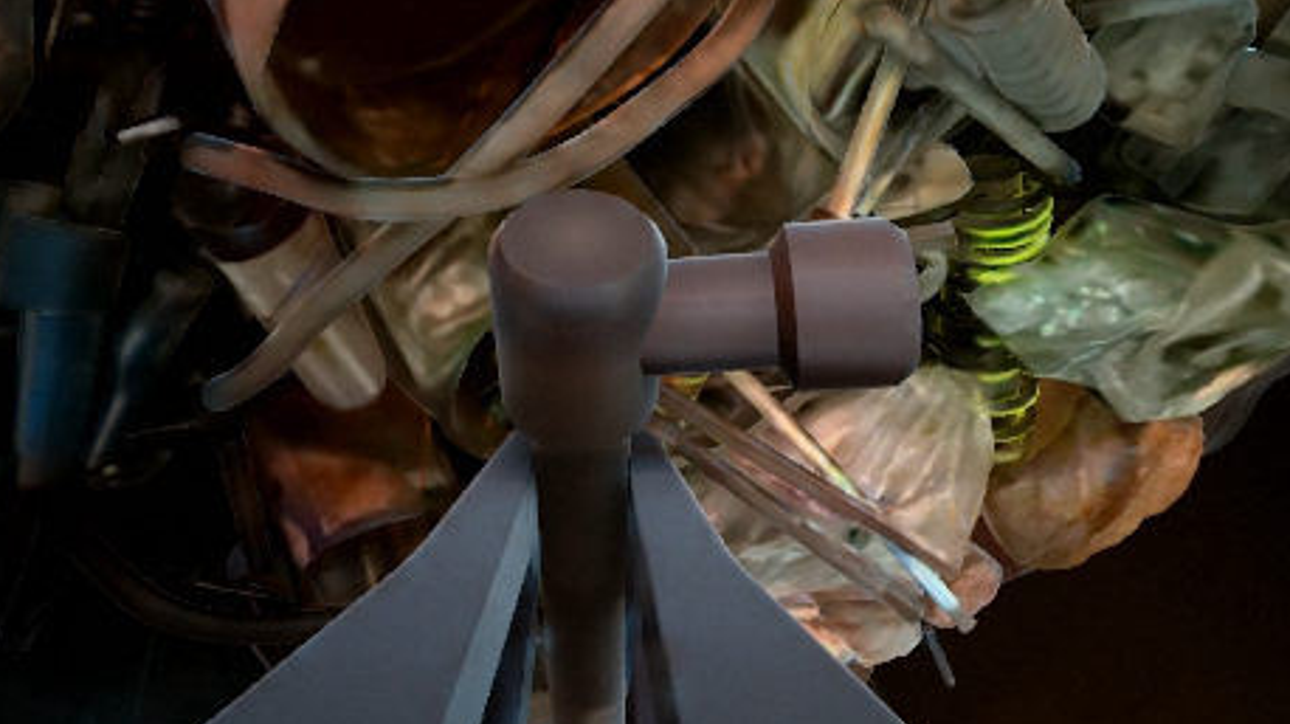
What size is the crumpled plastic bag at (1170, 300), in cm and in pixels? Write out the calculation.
Actual span ≈ 11.4 cm
Edges: (1101, 194), (1229, 391)
Span in pixels = √((1229 − 1101)² + (391 − 194)²) = 235 px
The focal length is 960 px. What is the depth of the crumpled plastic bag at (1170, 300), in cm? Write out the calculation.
Distance from the camera = focal length × actual span / span in pixels = 960 × 11.4 / 235 = 46.6 cm
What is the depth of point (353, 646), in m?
0.066
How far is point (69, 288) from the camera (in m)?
0.425
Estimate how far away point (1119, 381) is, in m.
0.486
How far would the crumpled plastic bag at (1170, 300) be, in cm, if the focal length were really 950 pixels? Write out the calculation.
Distance from the camera = focal length × actual span / span in pixels = 950 × 11.4 / 235 = 46.1 cm
